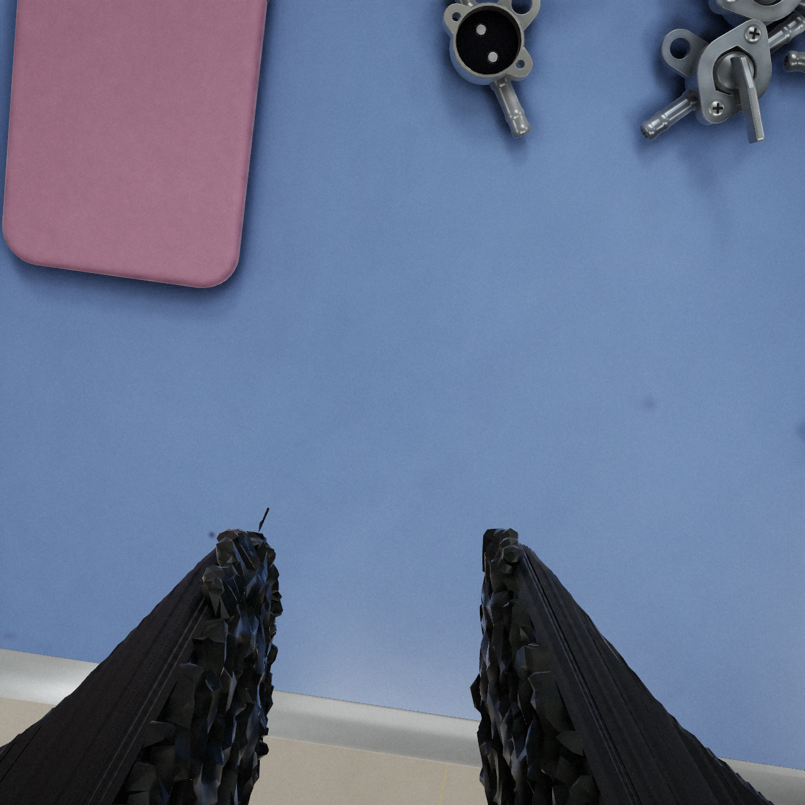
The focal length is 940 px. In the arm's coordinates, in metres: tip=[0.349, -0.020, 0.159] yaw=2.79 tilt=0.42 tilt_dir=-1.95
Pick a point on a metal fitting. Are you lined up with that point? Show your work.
Metal fitting: at (492, 44)
Going straight down, the gripper lands at: (383, 349)
Error right in the picture ≈ 0.030 m
Error up in the picture ≈ 0.092 m
Picture right, in the arm's axes = (cos(yaw), sin(yaw)) = (cos(2.79), sin(2.79)) = (-0.939, 0.344)
Picture up, in the arm's axes = (-sin(yaw), cos(yaw)) = (-0.344, -0.939)
Move = error right × picture right + error up × picture up = 0.030 × (-0.939, 0.344) + 0.092 × (-0.344, -0.939) = (-0.060, -0.076) m
Target = tip + move = (0.349, -0.020) + (-0.060, -0.076) = (0.289, -0.096) m
Length of the move = √((-0.060)² + (-0.076)²) = 0.097 m
Lined up (within 0.02 m)? 0.097 ≥ 0.02, so no
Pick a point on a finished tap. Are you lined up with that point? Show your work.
Finished tap: at (732, 68)
Going straight down, the gripper lands at: (383, 349)
Error right in the picture ≈ 0.098 m
Error up in the picture ≈ 0.086 m
Picture right, in the arm's axes = (cos(yaw), sin(yaw)) = (cos(2.79), sin(2.79)) = (-0.939, 0.344)
Picture up, in the arm's axes = (-sin(yaw), cos(yaw)) = (-0.344, -0.939)
Move = error right × picture right + error up × picture up = 0.098 × (-0.939, 0.344) + 0.086 × (-0.344, -0.939) = (-0.122, -0.047) m
Target = tip + move = (0.349, -0.020) + (-0.122, -0.047) = (0.227, -0.067) m
Length of the move = √((-0.122)² + (-0.047)²) = 0.131 m
Lined up (within 0.02 m)? 0.131 ≥ 0.02, so no
